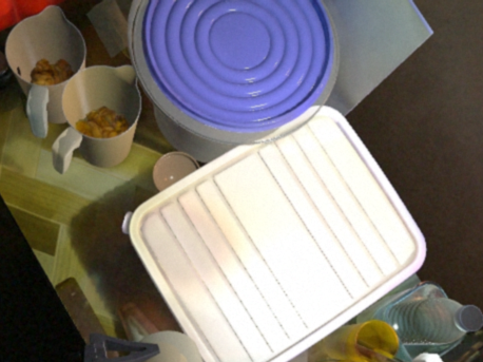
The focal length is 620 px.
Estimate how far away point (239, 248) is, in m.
0.873
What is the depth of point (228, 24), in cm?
82.7
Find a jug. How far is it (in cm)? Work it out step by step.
Location: (109, 153)
Endpoints: (63, 113), (135, 127)
Span in pixels = √((135 - 63)² + (127 - 113)²) = 73 px
Real span ≈ 10.8 cm
Distance = focal length · real span / span in pixels = 620 · 10.8 / 73 = 91.7 cm
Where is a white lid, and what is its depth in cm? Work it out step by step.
Location: (327, 213)
Endpoints: (169, 310), (384, 176)
Span in pixels = √((384 - 169)² + (310 - 176)²) = 253 px
Real span ≈ 37.6 cm
Distance = focal length · real span / span in pixels = 620 · 37.6 / 253 = 92.1 cm
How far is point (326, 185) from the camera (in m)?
0.912
